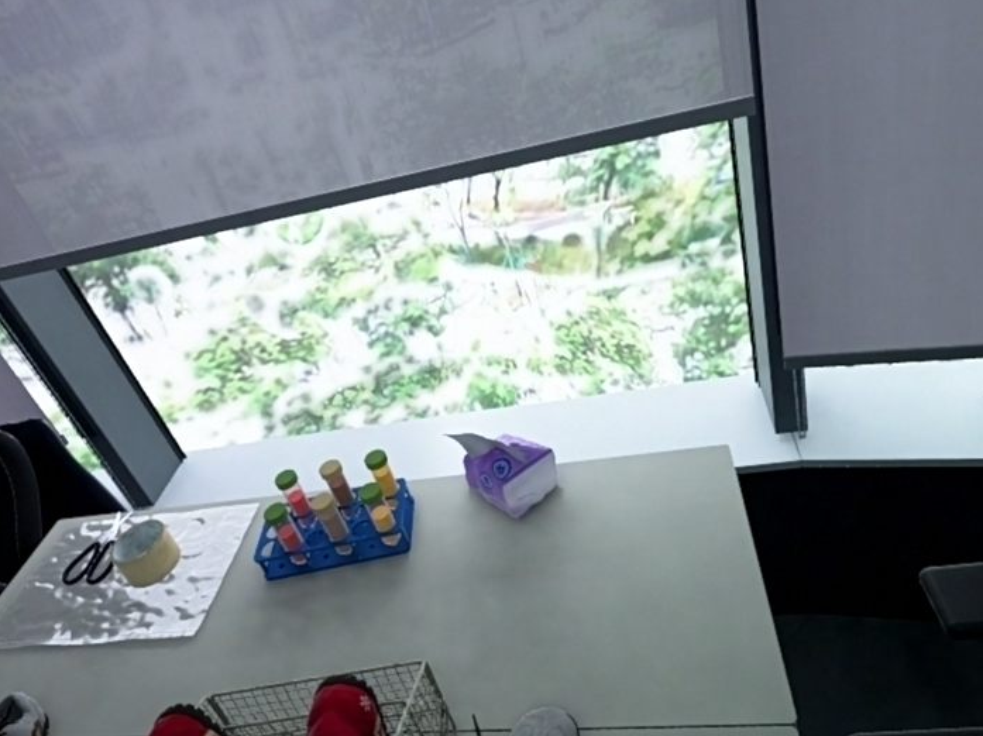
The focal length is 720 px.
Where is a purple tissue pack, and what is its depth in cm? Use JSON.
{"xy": [516, 471], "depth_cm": 102.8}
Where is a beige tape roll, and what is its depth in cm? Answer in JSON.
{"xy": [140, 563], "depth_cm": 110.2}
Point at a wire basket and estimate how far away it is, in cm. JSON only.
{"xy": [440, 708], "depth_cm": 76.7}
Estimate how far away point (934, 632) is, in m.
1.498
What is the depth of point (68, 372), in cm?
161.8
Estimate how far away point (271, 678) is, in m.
0.926
